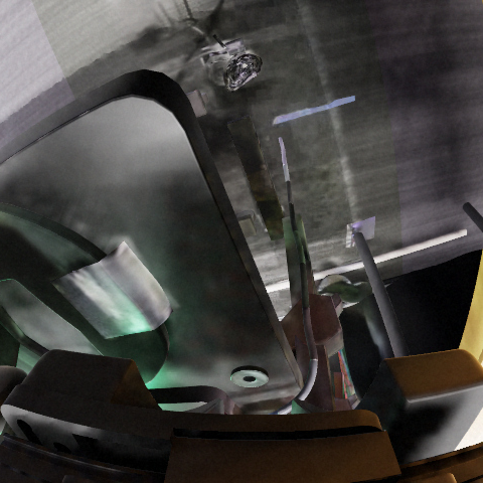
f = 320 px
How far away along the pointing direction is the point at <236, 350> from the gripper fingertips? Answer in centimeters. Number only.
1.2
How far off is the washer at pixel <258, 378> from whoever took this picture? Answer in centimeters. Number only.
16.0
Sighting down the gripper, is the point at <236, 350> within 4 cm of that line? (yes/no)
Yes
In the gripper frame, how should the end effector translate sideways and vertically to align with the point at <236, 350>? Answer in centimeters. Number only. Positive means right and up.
(-1.0, +2.8)
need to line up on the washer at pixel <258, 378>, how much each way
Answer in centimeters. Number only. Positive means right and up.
(+0.0, +0.4)
